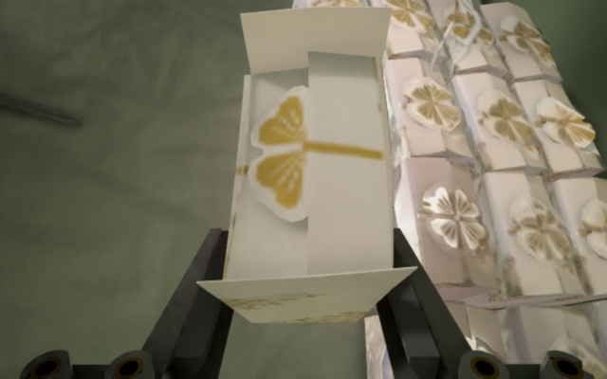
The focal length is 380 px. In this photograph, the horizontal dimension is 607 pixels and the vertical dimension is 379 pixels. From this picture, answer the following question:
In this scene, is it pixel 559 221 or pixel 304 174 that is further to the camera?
pixel 559 221

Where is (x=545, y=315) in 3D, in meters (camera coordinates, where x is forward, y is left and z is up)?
(0.234, -0.150, -0.079)

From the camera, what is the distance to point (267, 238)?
0.116 metres

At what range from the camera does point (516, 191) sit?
0.267m

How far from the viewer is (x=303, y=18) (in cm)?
12.7

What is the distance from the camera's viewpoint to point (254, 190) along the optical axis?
121 millimetres

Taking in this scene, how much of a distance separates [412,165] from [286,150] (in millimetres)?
156

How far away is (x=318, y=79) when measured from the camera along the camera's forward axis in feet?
0.439

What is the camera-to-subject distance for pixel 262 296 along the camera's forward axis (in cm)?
10.8

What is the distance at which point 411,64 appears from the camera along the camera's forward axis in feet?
0.974

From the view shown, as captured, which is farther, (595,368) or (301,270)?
(595,368)

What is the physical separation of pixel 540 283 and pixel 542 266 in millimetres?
12

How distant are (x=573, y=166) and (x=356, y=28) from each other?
9.99 inches

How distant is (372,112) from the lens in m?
0.131

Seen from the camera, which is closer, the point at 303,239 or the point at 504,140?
the point at 303,239

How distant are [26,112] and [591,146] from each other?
45.2 centimetres

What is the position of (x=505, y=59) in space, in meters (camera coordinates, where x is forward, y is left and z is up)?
(0.335, -0.180, 0.116)
